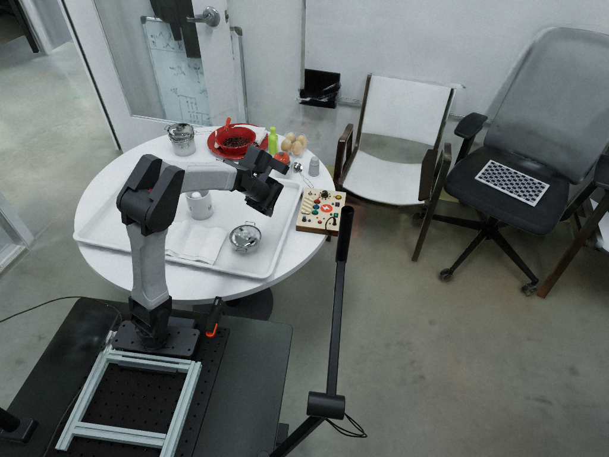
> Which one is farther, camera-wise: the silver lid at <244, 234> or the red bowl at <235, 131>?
The red bowl.
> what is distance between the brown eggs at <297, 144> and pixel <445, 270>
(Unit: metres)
1.09m.
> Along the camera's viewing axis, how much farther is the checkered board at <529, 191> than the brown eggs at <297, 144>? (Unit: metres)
0.28m.
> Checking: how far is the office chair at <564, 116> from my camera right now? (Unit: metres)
1.75m.
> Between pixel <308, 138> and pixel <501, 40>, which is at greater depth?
Pixel <308, 138>.
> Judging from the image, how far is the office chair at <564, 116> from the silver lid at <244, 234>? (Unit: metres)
1.59m.
